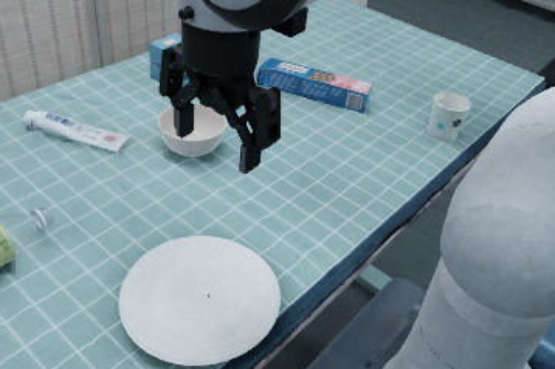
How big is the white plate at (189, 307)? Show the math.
Actual size ≈ 20.4 cm
Edges: (119, 300), (280, 300)
Apparent size = 280 − 119 = 161 px
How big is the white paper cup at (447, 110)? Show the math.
Actual size ≈ 10.0 cm
Edges: (434, 138), (456, 93)
Apparent size = √((456 − 434)² + (138 − 93)²) = 50 px
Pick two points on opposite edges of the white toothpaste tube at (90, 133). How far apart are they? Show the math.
Actual size ≈ 16.9 cm
Edges: (32, 118), (125, 143)
Apparent size = √((125 − 32)² + (143 − 118)²) = 96 px
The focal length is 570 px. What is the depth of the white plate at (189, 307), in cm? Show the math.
Distance = focal length × actual size / apparent size = 570 × 20.4 / 161 = 72.2 cm
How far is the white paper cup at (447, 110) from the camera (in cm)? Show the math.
Distance = focal length × actual size / apparent size = 570 × 10.0 / 50 = 114.0 cm
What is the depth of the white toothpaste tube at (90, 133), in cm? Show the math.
Distance = focal length × actual size / apparent size = 570 × 16.9 / 96 = 100.3 cm
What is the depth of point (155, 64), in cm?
115.9
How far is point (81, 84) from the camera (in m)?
1.142
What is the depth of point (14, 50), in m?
1.331
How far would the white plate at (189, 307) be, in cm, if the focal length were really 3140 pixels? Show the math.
Distance = focal length × actual size / apparent size = 3140 × 20.4 / 161 = 397.9 cm
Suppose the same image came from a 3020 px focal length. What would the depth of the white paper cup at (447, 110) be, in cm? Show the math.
Distance = focal length × actual size / apparent size = 3020 × 10.0 / 50 = 604.0 cm
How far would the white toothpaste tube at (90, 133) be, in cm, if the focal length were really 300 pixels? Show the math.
Distance = focal length × actual size / apparent size = 300 × 16.9 / 96 = 52.8 cm
